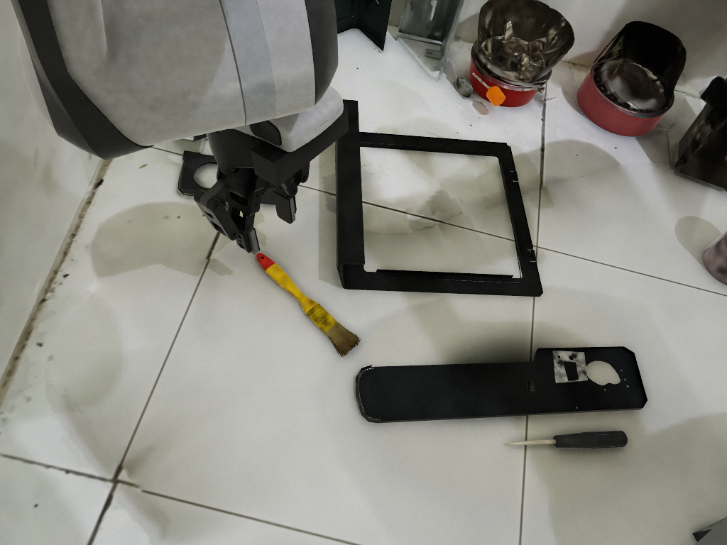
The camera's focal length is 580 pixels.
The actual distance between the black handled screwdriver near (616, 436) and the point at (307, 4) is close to 54 centimeters.
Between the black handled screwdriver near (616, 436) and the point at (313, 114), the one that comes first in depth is the point at (313, 114).
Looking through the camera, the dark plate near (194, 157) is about 76 centimeters away.
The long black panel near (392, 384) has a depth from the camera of 64 centimeters.
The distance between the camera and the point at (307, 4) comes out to 32 centimeters.
